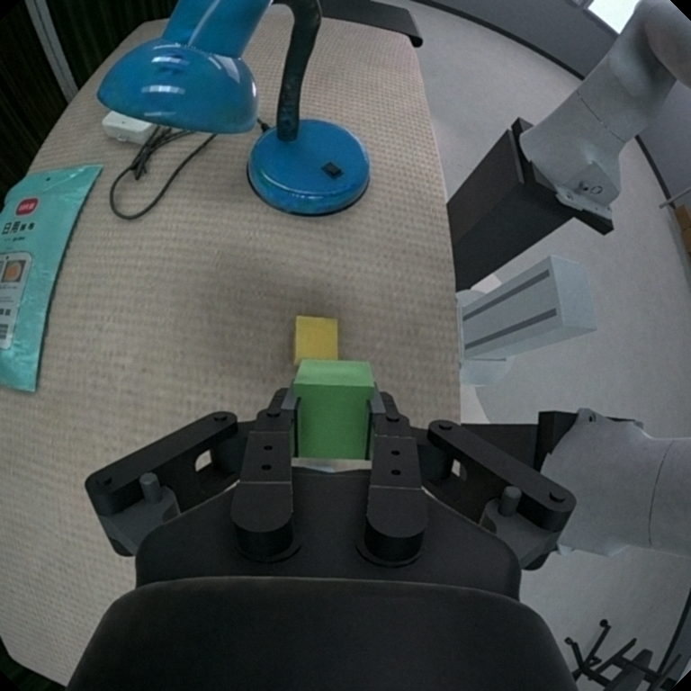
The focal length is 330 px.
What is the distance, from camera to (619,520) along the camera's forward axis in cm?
19.1

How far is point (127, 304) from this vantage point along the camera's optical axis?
0.269 metres

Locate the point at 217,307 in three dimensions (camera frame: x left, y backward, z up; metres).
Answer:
(0.119, -0.287, 0.036)

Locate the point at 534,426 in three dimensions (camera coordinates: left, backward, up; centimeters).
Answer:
(-22.3, -33.2, -9.5)

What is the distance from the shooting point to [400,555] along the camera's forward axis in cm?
5.2

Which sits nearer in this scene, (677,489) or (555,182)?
(677,489)

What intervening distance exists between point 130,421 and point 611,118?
66.5 centimetres

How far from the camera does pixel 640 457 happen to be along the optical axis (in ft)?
0.652

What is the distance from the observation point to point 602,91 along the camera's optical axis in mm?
238

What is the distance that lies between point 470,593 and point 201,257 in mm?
329

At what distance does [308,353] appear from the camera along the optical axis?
0.851ft

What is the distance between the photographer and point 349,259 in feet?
1.060

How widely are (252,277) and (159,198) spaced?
0.149m

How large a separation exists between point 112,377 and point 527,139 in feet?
2.107

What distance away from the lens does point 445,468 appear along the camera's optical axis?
0.106 meters

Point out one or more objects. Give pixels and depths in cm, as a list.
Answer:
- black lamp power cord (136, 163): 28.5 cm
- blue desk lamp (160, 75): 10.5 cm
- green block (344, 386): 13.1 cm

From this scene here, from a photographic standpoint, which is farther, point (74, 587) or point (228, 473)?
point (74, 587)

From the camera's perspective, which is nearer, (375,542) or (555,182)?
(375,542)
